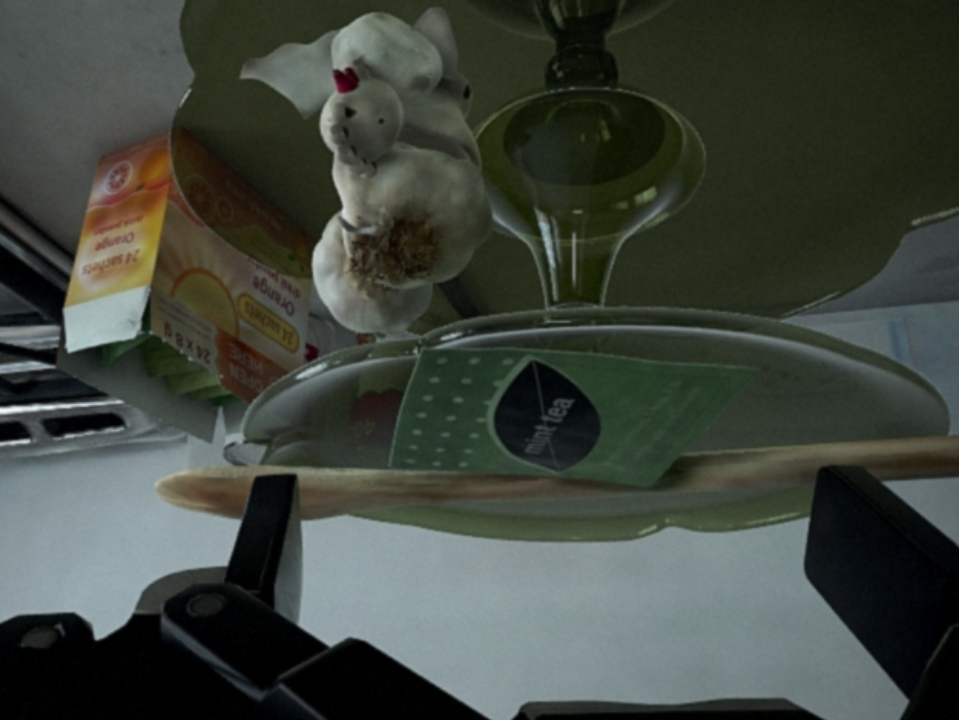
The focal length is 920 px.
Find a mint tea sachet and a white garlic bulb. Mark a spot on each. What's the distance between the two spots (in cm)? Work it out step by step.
Mint tea sachet: at (651, 419), depth ≈ 24.7 cm
White garlic bulb: at (385, 226), depth ≈ 28.0 cm
Offset in the image plane ≈ 9.1 cm
Depth offset = 28.0 − 24.7 = 3.3 cm
Straight-line distance = √(offset in the image plane² + depth offset²) = √(9.1² + 3.3²) = 9.7 cm
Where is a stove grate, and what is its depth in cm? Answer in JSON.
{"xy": [3, 266], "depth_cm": 61.1}
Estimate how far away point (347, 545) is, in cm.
75.3
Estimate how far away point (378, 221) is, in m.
0.290
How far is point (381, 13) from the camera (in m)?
0.283
